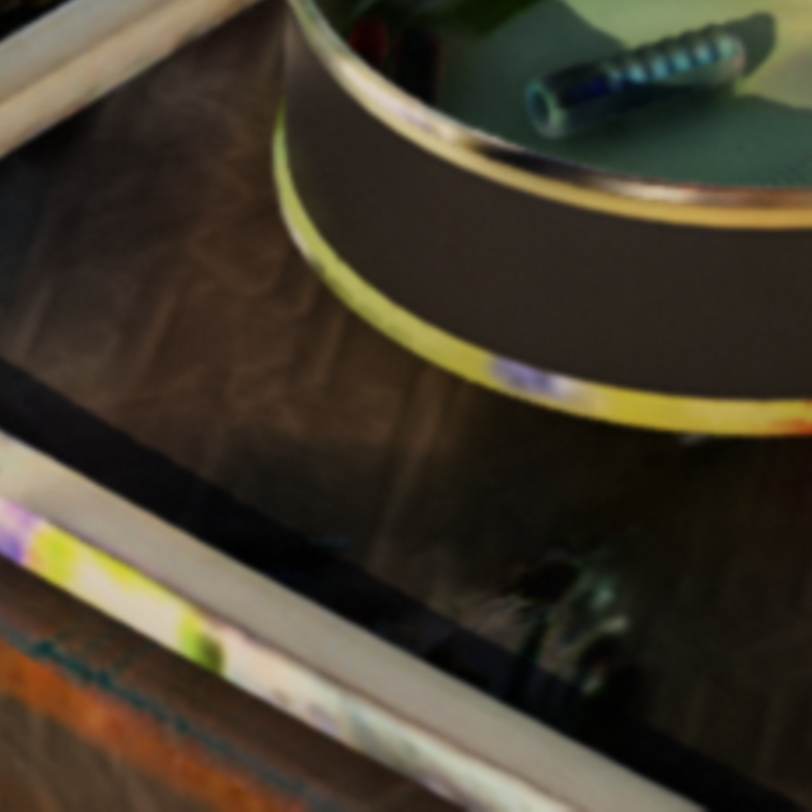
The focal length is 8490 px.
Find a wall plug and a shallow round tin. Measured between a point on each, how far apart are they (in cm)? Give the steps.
Wall plug: at (642, 85), depth ≈ 118.0 cm
Shallow round tin: at (778, 281), depth ≈ 111.3 cm
Gap across the image ≈ 3.0 cm
Depth gap = 118.0 − 111.3 = 6.7 cm
Distance = √(gap across the image² + depth gap²) = √(3.0² + 6.7²) = 7.3 cm
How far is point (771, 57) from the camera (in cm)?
119.9
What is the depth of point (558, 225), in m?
1.115
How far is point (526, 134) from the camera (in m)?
1.180
